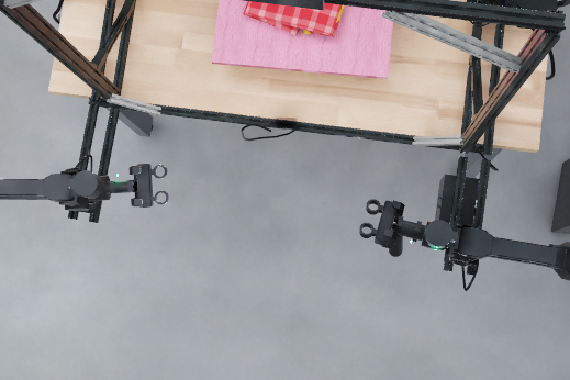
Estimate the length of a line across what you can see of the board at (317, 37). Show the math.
True span ≈ 42.3 cm
Endpoints: (215, 29), (390, 44)
Span in pixels = √((390 − 215)² + (44 − 29)²) = 176 px
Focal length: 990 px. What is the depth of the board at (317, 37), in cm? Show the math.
Distance from the camera = focal length × true span / span in pixels = 990 × 42.3 / 176 = 237.9 cm
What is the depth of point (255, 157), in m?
3.343
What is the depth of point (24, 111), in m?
3.460
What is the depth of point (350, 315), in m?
3.224
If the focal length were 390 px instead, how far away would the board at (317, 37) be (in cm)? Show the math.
Distance from the camera = focal length × true span / span in pixels = 390 × 42.3 / 176 = 93.7 cm
